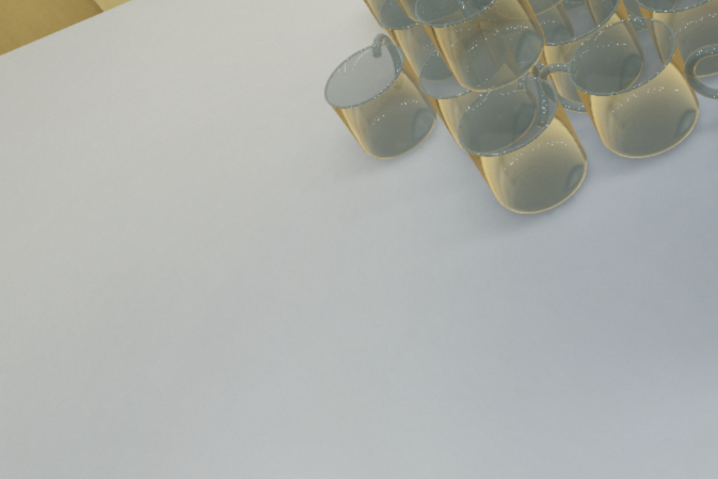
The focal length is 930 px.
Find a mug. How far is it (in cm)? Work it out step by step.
Position in the image: (613, 74)
Edges: (592, 34), (670, 148)
Span in the image = √((670 − 592)² + (148 − 34)²) = 138 px
Real span ≈ 7.1 cm
Distance = focal length × real span ÷ span in the image = 930 × 7.1 ÷ 138 = 47.8 cm
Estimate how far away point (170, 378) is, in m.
0.53
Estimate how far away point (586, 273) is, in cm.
44.2
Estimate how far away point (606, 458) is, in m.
0.37
